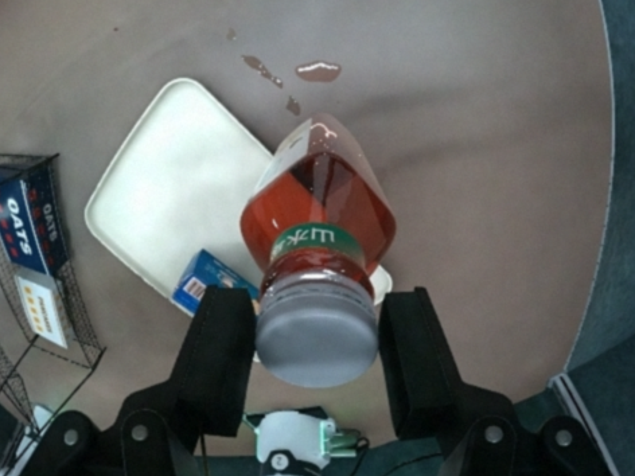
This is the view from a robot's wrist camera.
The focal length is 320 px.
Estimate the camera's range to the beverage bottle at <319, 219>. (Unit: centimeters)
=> 13.0
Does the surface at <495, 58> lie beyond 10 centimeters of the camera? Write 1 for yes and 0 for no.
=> 1
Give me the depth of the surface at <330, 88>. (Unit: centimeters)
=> 30.2
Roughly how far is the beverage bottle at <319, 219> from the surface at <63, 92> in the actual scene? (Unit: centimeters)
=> 40.5
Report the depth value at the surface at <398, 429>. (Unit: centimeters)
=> 7.2
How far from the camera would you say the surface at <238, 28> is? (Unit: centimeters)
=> 26.9
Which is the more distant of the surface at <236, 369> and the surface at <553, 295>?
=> surface at <553, 295>
